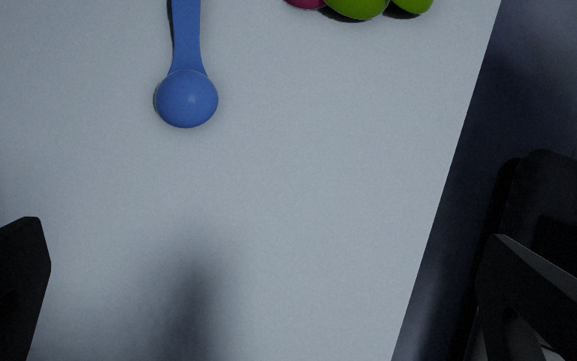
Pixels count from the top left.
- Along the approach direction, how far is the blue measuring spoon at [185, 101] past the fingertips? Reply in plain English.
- Approx. 0.167 m.
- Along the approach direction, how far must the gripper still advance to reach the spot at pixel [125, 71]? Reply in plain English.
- Close to 0.194 m.
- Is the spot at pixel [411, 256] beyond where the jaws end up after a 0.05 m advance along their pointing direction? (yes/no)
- Yes.
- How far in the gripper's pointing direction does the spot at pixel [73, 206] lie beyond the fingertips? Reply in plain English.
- 0.131 m or so.
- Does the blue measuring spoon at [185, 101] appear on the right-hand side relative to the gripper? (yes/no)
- No.
